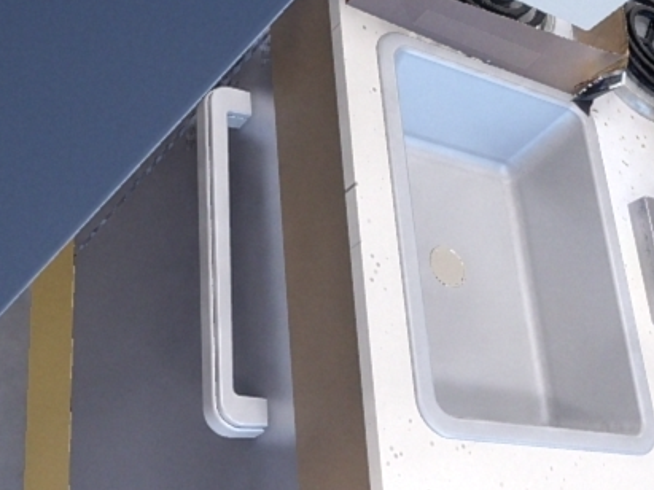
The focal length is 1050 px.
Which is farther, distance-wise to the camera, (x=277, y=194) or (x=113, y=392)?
(x=113, y=392)

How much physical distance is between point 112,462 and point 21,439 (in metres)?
0.241

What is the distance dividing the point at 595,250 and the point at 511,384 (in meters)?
0.106

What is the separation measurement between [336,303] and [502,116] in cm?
20.8

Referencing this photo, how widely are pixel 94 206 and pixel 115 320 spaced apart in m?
0.418

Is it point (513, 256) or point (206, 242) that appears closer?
point (206, 242)

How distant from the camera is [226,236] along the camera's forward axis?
679mm

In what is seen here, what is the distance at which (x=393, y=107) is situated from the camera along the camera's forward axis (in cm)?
62.4

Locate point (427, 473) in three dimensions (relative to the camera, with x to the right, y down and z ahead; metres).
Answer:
(0.051, 0.117, 0.529)

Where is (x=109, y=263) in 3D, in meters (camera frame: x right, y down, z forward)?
(-0.189, 0.016, 0.932)

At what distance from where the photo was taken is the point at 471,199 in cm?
73.3

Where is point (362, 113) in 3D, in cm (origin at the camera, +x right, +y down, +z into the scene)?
(2.1, -7.6, 61.2)

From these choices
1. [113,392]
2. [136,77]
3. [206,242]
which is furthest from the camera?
[113,392]

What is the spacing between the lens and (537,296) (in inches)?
28.15

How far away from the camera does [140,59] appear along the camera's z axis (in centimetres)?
39.2

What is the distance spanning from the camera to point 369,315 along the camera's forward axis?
1.811ft

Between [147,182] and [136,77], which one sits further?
[147,182]

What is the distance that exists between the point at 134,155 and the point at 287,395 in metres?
0.221

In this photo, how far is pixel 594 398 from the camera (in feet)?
2.166

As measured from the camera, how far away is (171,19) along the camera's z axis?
0.373 m

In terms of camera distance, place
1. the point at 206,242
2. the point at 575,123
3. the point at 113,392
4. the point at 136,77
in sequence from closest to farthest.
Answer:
1. the point at 136,77
2. the point at 206,242
3. the point at 575,123
4. the point at 113,392

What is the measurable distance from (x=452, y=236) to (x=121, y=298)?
319mm

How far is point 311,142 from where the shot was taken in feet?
2.139
